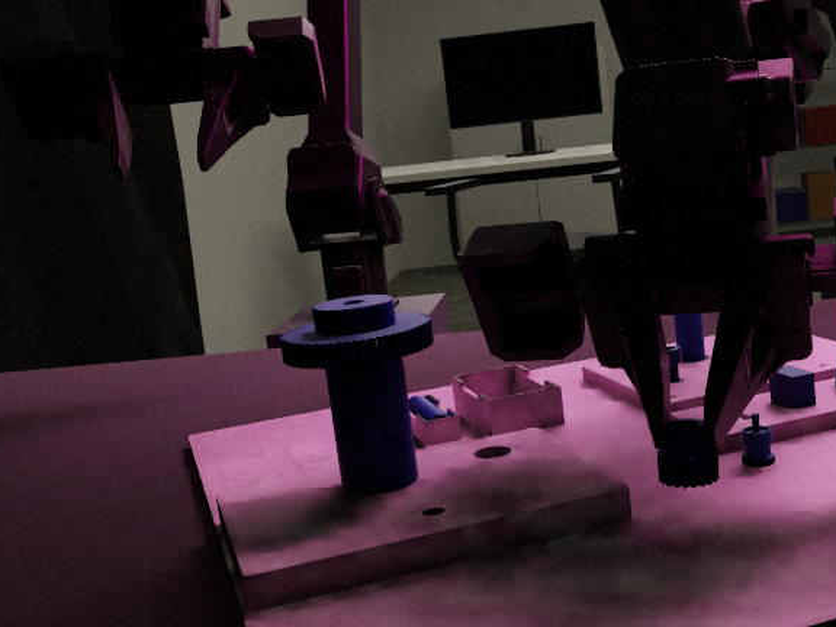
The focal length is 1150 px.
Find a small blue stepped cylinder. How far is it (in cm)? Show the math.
Position in the image: (755, 452)
Edge pixels: (756, 412), (758, 467)
Span in pixels = √((758 − 756)² + (467 − 412)²) = 55 px
Actual span ≈ 2.3 cm
Distance = focal length × actual span ÷ span in pixels = 1150 × 2.3 ÷ 55 = 48.1 cm
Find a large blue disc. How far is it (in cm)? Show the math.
Position in the image: (363, 337)
Edge pixels: (280, 341), (430, 320)
Span in pixels = √((430 − 280)² + (341 − 320)²) = 151 px
Actual span ≈ 6.1 cm
Distance = focal length × actual span ÷ span in pixels = 1150 × 6.1 ÷ 151 = 46.5 cm
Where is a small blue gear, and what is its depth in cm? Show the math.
Position in the image: (684, 469)
Edge pixels: (685, 418), (689, 486)
Span in pixels = √((689 − 685)² + (486 − 418)²) = 68 px
Actual span ≈ 2.5 cm
Distance = focal length × actual span ÷ span in pixels = 1150 × 2.5 ÷ 68 = 42.3 cm
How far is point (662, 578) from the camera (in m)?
0.40
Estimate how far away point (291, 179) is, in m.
1.00
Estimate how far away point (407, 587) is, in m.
0.41
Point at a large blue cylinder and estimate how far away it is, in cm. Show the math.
Position in the image: (373, 447)
Edge pixels: (333, 433), (411, 423)
Span in pixels = √((411 − 333)² + (433 − 423)²) = 79 px
Actual span ≈ 3.2 cm
Distance = focal length × actual span ÷ span in pixels = 1150 × 3.2 ÷ 79 = 46.6 cm
